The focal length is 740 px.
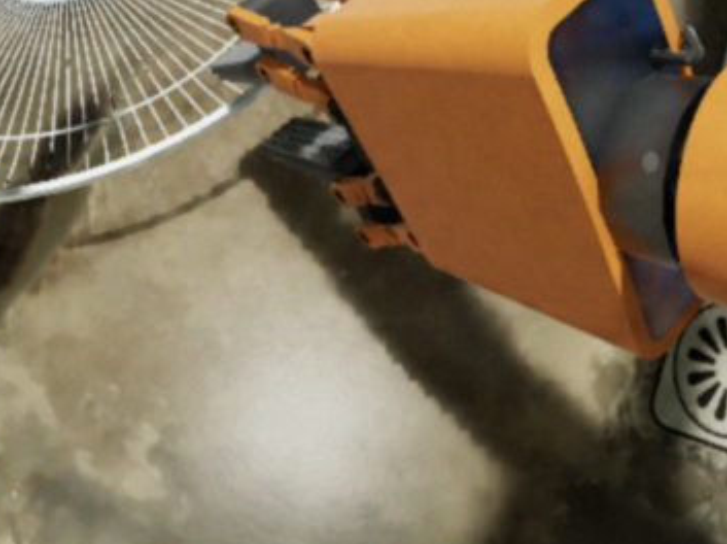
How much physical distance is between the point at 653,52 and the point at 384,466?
0.26 metres

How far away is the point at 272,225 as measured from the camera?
38.0 centimetres

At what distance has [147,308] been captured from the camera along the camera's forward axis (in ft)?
1.20

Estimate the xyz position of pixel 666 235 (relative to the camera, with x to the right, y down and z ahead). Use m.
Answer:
(0.053, -0.005, 0.121)

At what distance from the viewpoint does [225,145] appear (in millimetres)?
391

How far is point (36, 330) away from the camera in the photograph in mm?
357

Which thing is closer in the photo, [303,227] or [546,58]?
[546,58]

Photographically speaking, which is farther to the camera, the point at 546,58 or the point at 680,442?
the point at 680,442

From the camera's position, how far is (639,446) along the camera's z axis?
1.177ft

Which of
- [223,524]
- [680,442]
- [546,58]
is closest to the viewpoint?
[546,58]

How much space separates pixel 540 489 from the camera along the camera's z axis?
35.1 cm

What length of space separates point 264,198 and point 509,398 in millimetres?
163

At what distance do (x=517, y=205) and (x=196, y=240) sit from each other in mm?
254

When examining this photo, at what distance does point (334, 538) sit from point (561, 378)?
0.14m

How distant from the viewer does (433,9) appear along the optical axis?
0.14m

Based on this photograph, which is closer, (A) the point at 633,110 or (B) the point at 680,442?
(A) the point at 633,110

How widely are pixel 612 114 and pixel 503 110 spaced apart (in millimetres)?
20

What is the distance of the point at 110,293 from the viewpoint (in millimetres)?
365

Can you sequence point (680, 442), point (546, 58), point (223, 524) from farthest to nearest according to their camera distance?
point (680, 442) > point (223, 524) > point (546, 58)

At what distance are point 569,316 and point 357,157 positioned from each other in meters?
0.12

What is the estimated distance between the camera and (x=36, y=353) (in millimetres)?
354

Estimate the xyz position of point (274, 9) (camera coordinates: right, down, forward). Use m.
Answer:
(-0.027, -0.082, 0.219)

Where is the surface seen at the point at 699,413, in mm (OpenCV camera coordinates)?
(179, 78, 363)
